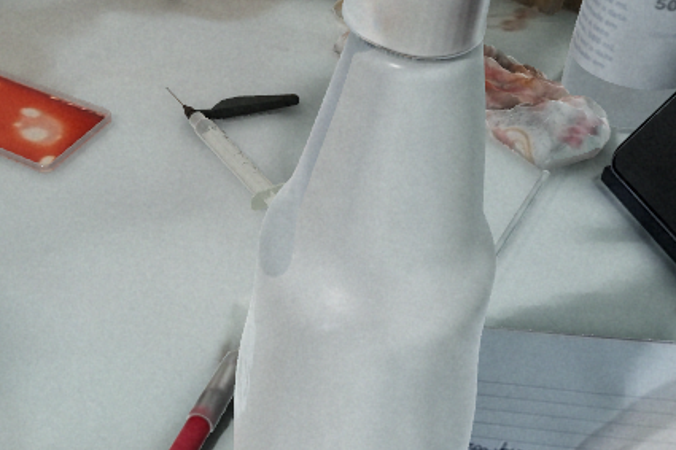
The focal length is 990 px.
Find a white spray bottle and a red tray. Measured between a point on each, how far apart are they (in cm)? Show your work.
White spray bottle: at (387, 441), depth ≈ 26.6 cm
Red tray: at (43, 132), depth ≈ 52.7 cm
Gap in the image plane ≈ 19.8 cm
Depth gap = 52.7 - 26.6 = 26.1 cm
Total distance = √(gap in the image plane² + depth gap²) = √(19.8² + 26.1²) = 32.8 cm
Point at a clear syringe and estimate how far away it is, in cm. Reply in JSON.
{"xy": [196, 120], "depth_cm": 52.3}
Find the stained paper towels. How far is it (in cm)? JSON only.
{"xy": [535, 107], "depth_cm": 51.4}
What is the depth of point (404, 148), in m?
0.225
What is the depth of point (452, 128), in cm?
22.4
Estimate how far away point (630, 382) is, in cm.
39.4
